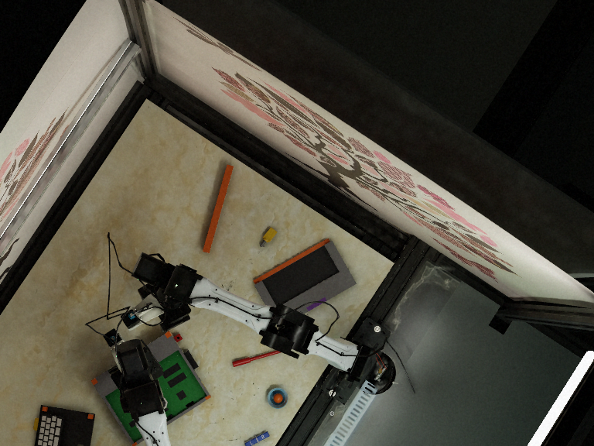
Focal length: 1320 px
From the viewpoint of this photo, the bar at (214, 217) is 3.06 meters away.
The camera sees the surface at (424, 255) at a depth of 3.11 meters.
From the viewpoint of this photo, the surface at (288, 218) is 3.09 meters away.
The camera is separated from the surface at (41, 237) by 3.08 meters.
The z-distance from the camera to the surface at (390, 228) is 3.16 meters.
The z-distance from the camera to the surface at (199, 199) is 3.08 meters.
Seen from the camera, the surface at (157, 304) lies at a depth of 2.87 meters.
Relative to the camera, the surface at (516, 201) sits at a depth of 2.47 meters.
